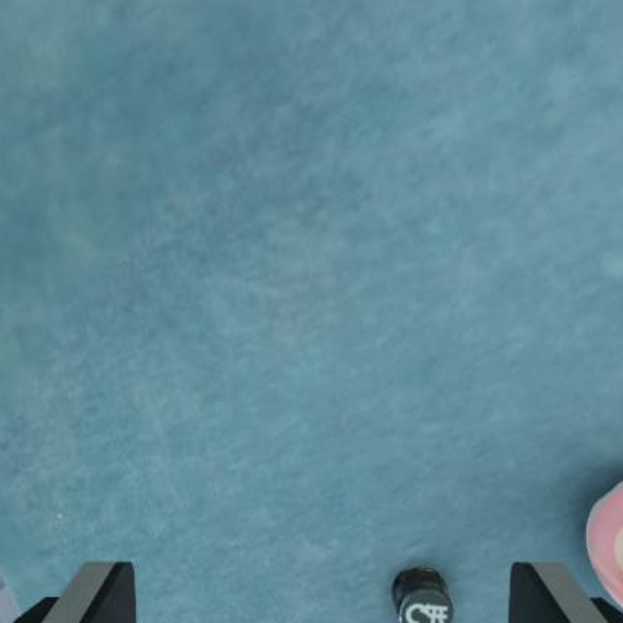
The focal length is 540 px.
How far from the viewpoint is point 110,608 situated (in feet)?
0.266

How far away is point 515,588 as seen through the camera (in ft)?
0.293

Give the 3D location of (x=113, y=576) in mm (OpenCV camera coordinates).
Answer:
(-30, 40, 84)

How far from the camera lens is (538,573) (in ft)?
0.277

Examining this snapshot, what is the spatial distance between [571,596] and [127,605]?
6.8cm

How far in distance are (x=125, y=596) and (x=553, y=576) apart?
0.066 m

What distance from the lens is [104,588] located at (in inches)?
3.18

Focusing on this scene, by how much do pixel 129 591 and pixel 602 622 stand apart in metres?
0.070

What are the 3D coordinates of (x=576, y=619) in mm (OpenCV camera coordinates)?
(36, 41, 75)

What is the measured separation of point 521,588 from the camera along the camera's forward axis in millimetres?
87

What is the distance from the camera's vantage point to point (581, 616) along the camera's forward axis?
0.247 ft

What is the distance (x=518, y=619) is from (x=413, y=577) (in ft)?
0.728

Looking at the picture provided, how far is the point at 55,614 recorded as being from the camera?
76mm

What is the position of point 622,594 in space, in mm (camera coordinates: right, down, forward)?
(140, 127, 249)

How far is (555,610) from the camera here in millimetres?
76

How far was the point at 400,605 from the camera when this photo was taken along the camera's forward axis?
282 mm
